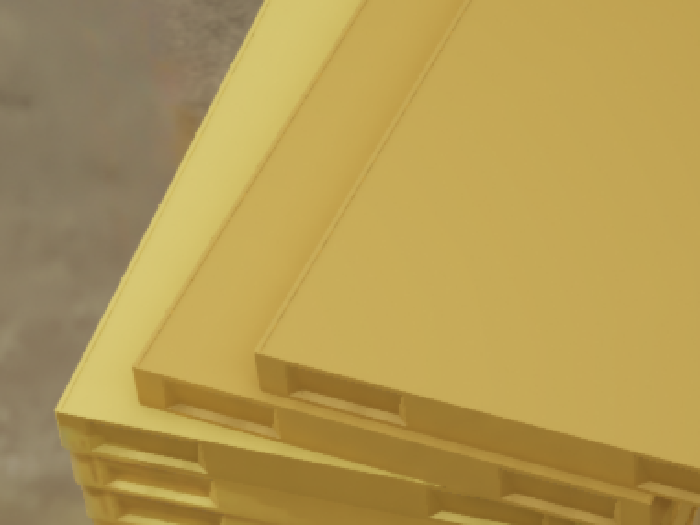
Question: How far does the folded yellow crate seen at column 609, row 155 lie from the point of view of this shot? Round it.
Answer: 270 cm

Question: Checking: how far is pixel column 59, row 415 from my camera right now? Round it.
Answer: 267 cm

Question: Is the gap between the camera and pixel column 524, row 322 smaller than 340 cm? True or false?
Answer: true

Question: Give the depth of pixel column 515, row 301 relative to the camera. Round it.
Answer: 260 cm

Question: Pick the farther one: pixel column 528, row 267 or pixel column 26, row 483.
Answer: pixel column 26, row 483

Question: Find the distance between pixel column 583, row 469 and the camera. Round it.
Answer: 253 cm

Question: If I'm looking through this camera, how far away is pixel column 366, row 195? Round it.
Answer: 269 cm

